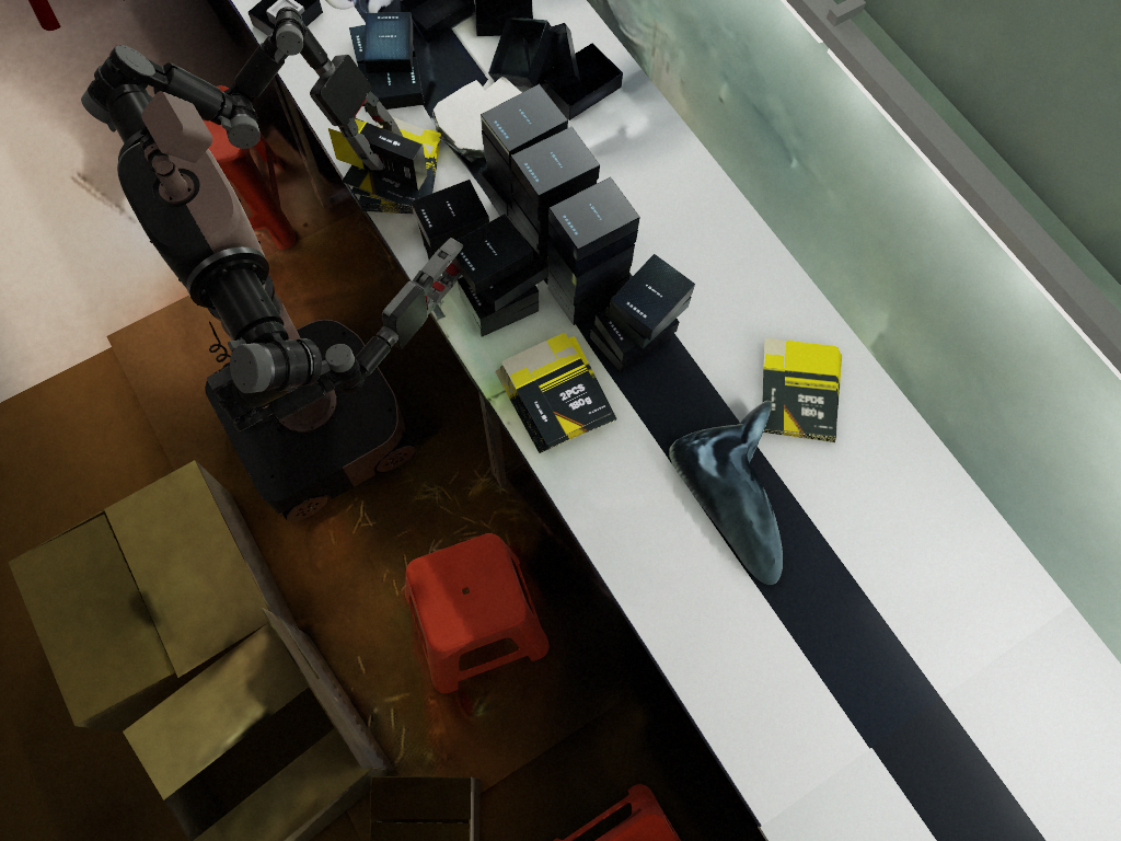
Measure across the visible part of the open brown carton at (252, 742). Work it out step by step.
True size ≈ 54.1 cm
Endpoints: (197, 675), (323, 828)
Size in the image = √((323 − 197)² + (828 − 675)²) = 198 px
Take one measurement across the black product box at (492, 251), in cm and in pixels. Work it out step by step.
True size ≈ 17.7 cm
Endpoints: (459, 271), (522, 235)
Size in the image = √((522 − 459)² + (271 − 235)²) = 73 px
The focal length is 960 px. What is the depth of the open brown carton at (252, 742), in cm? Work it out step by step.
Distance from the camera = focal length × true size / size in the image = 960 × 54.1 / 198 = 262.3 cm
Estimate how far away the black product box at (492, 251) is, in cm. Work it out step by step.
Distance from the camera = focal length × true size / size in the image = 960 × 17.7 / 73 = 232.8 cm
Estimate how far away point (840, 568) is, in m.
2.292
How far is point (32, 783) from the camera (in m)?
2.783
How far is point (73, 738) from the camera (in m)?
2.830
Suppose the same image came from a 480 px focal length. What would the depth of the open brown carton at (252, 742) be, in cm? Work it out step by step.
Distance from the camera = focal length × true size / size in the image = 480 × 54.1 / 198 = 131.2 cm
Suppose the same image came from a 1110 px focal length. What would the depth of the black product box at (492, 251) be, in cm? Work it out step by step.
Distance from the camera = focal length × true size / size in the image = 1110 × 17.7 / 73 = 269.1 cm
